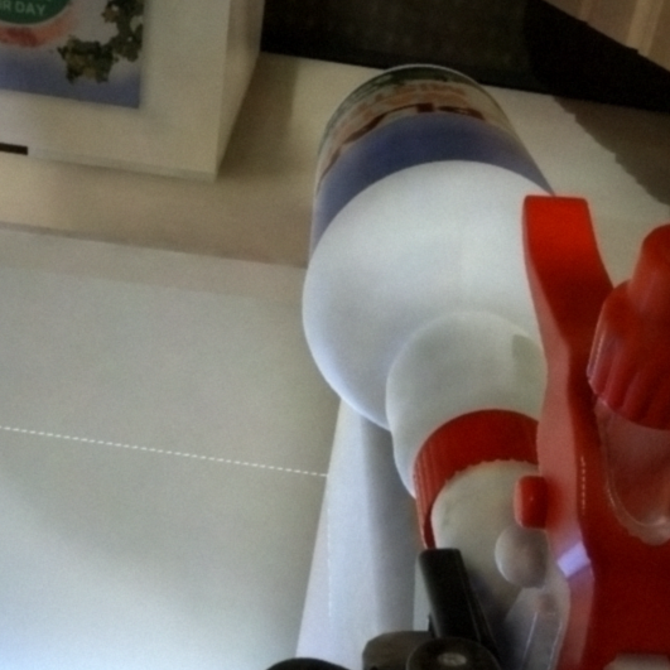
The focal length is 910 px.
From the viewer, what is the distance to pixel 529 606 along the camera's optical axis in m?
0.132

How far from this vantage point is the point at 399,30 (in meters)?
1.130

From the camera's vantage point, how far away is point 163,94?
573 millimetres

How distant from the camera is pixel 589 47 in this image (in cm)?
114.3

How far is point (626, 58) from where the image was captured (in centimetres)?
115.0

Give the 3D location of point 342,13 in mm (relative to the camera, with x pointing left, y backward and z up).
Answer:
(-9, -1120, 394)

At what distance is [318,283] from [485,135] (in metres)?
0.076

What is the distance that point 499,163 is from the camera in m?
0.258

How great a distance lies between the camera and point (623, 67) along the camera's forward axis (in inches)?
45.47

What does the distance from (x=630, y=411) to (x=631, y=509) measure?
0.048 ft

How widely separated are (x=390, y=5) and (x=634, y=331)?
1100mm

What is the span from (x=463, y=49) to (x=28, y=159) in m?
0.705

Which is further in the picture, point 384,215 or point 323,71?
point 323,71

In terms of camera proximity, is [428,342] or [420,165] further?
[420,165]

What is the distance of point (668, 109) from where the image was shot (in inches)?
42.57

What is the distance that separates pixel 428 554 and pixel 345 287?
0.099 metres

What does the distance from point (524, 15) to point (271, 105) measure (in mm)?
463

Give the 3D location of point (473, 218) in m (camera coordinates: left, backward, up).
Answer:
(-0.036, -0.235, 0.030)

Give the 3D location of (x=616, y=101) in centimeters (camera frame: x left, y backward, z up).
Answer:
(-33.2, -107.5, 27.6)

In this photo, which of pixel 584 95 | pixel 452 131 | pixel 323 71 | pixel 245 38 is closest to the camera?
pixel 452 131

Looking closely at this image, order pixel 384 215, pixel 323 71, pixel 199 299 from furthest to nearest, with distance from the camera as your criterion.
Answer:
1. pixel 323 71
2. pixel 199 299
3. pixel 384 215

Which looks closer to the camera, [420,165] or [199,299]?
[420,165]

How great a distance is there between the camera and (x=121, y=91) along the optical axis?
1.871ft
